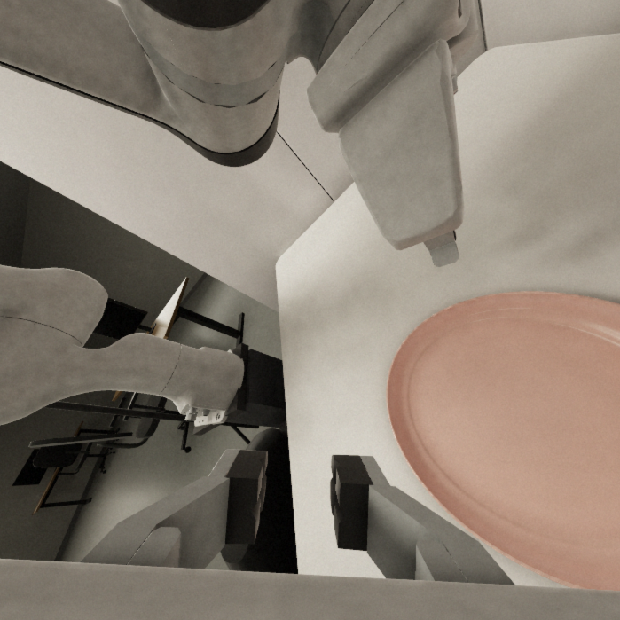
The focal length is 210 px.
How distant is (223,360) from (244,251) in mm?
330

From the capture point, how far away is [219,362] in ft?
1.514

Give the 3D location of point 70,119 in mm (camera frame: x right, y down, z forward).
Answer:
(-442, -347, 388)

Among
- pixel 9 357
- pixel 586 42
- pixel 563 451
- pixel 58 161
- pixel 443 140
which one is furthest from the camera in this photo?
pixel 58 161

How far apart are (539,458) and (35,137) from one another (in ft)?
2.767

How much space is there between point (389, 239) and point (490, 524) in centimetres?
22.2

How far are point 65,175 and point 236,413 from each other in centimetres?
61.4

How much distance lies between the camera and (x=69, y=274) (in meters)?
0.341

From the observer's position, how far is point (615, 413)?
147mm

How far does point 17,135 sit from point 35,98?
0.080 meters

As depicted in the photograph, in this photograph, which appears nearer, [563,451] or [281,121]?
[563,451]

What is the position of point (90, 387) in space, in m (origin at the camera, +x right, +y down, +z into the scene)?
(-0.354, 0.127, 0.318)

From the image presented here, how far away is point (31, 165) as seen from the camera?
0.410 metres

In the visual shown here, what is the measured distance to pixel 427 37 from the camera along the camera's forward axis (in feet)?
0.308

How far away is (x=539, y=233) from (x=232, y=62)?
30.4 cm

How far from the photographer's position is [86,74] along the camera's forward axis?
16.3 centimetres

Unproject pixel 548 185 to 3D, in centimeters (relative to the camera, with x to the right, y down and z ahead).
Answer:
(25.8, -13.2, 24.4)

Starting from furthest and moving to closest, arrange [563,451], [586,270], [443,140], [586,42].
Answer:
[586,42]
[586,270]
[563,451]
[443,140]

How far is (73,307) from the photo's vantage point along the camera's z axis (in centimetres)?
32.4

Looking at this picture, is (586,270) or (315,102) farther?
(586,270)

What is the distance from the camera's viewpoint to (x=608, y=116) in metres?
0.237

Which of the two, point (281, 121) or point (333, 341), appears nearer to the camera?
point (333, 341)

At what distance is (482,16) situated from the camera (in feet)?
1.436
